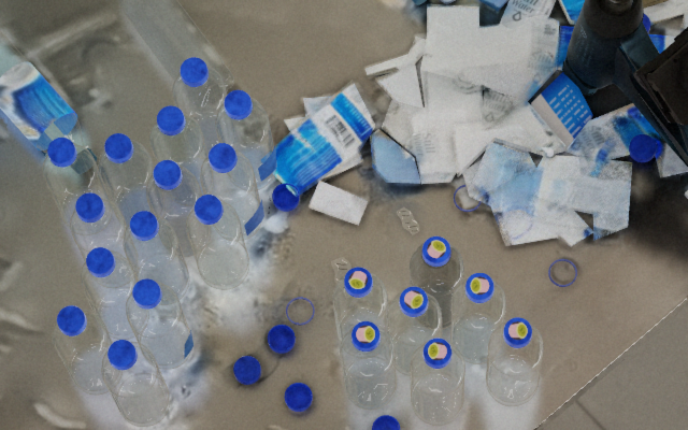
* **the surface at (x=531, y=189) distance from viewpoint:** 2.65 meters
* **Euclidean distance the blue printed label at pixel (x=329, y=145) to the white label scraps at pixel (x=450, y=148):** 0.13 meters
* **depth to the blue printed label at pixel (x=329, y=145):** 2.67 meters
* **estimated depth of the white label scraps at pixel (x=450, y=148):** 2.67 meters
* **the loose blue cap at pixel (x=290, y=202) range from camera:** 2.66 meters
